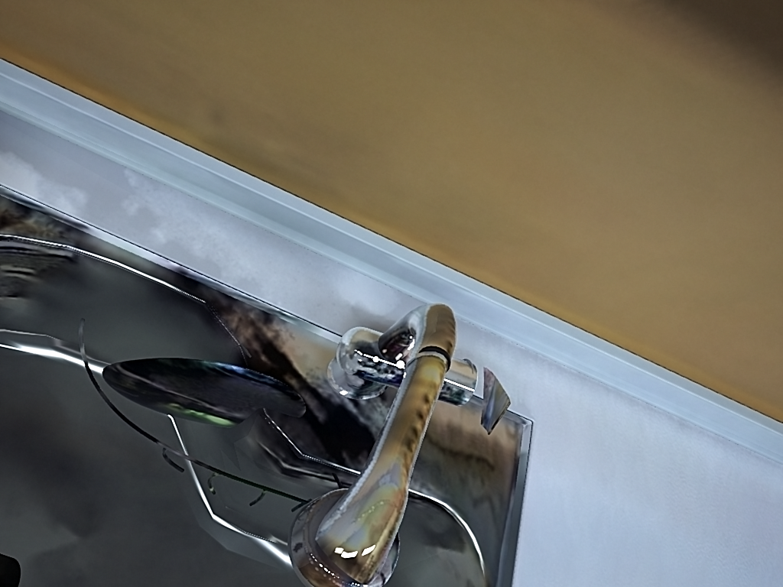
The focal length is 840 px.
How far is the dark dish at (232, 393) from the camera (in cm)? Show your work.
True size ≈ 19.2 cm
Edge pixels: (102, 375), (305, 409)
Apparent size = √((305 - 102)² + (409 - 375)²) = 206 px
Distance from the camera = focal length × true size / apparent size = 840 × 19.2 / 206 = 78.3 cm
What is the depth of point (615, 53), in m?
0.595
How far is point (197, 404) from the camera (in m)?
0.772
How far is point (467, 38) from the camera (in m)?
0.611
